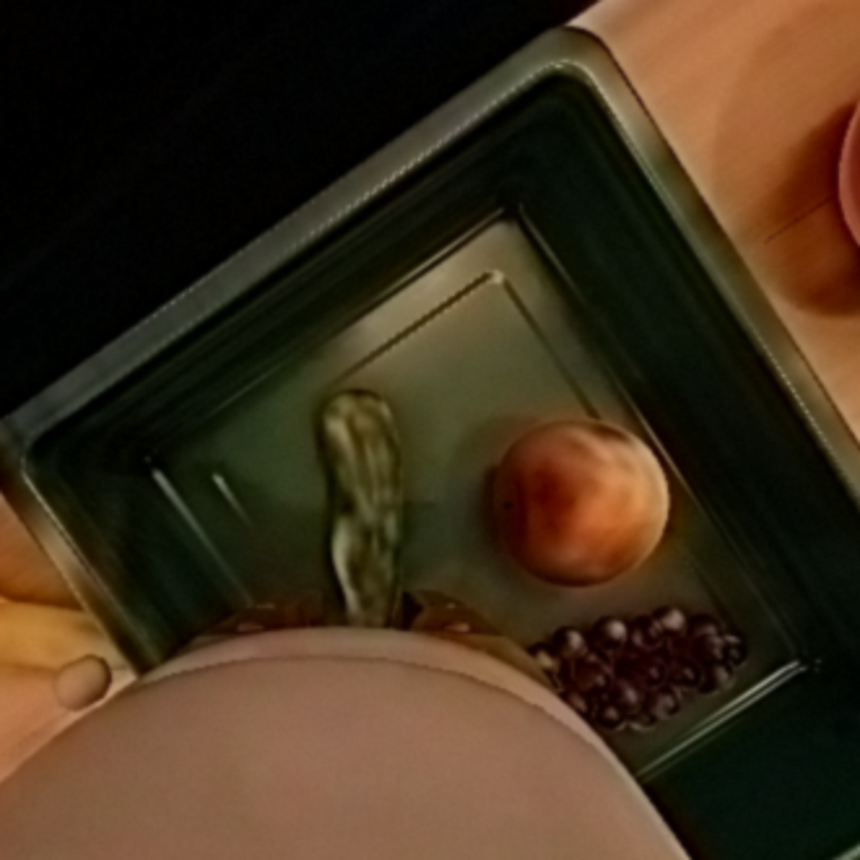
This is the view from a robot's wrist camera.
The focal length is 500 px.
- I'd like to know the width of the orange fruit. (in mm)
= 70
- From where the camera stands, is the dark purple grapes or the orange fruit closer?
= orange fruit
